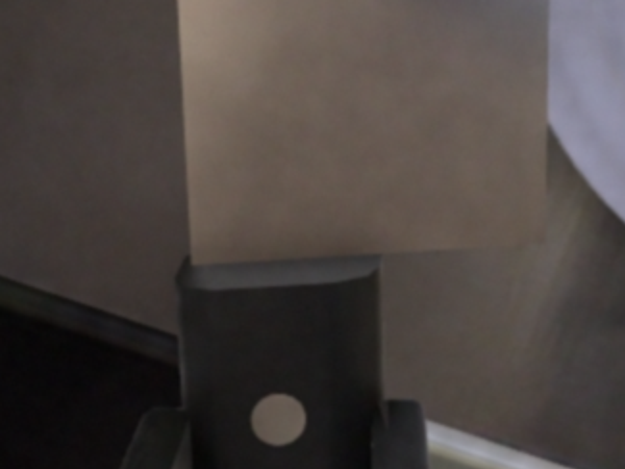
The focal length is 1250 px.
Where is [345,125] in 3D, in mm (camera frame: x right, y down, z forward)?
(4, -14, 156)

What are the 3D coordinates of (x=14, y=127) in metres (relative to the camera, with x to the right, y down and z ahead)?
(-0.098, -0.035, 0.414)

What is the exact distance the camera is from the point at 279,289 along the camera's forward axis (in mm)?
152

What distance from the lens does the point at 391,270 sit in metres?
0.418

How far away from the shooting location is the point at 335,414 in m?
0.157

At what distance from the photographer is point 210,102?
0.157 m

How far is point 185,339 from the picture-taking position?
157 millimetres

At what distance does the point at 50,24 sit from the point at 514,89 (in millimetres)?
277

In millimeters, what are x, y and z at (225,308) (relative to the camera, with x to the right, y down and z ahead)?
(-11, 9, 153)

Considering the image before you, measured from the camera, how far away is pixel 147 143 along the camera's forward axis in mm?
412

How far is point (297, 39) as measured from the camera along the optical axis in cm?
15.4

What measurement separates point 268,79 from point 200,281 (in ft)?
0.087

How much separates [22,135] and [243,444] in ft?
0.907

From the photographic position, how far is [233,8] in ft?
0.502

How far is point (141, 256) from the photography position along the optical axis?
423 mm
